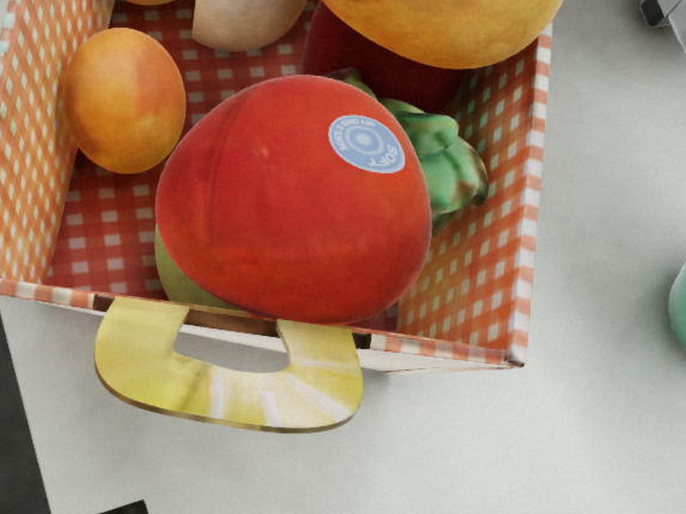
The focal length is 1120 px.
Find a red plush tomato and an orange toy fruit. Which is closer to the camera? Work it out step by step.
Red plush tomato: pixel (273, 165), depth ≈ 31.2 cm
Orange toy fruit: pixel (117, 71), depth ≈ 39.1 cm
Depths: 31.2 < 39.1
Answer: red plush tomato
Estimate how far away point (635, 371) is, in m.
0.444
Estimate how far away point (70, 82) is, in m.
0.404
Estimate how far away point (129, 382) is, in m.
0.307
